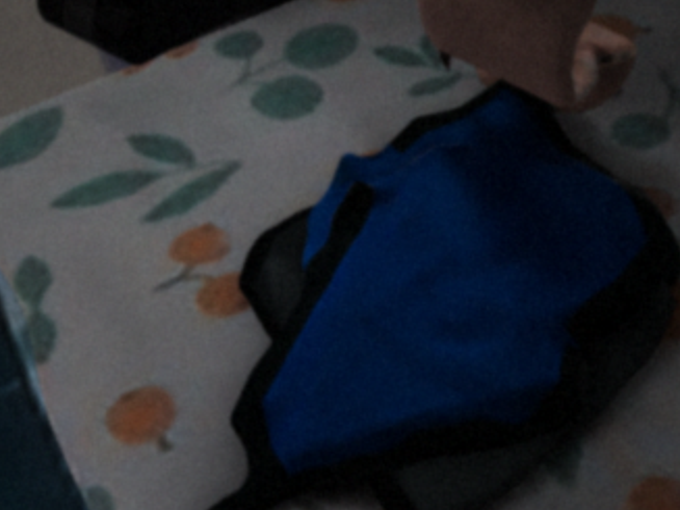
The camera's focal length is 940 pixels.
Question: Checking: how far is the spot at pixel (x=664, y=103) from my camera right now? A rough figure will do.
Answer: About 42 centimetres

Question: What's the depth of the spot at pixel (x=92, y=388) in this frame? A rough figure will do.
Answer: About 35 centimetres

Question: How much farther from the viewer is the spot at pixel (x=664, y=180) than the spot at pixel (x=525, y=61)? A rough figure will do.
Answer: About 8 centimetres

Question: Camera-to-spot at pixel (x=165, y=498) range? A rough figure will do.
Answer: About 32 centimetres

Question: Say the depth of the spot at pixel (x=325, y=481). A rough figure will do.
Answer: About 31 centimetres

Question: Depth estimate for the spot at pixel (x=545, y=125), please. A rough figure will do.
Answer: About 39 centimetres

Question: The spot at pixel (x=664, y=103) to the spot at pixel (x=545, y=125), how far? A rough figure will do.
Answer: About 6 centimetres

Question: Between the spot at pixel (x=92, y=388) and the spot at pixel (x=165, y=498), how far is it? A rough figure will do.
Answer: About 6 centimetres

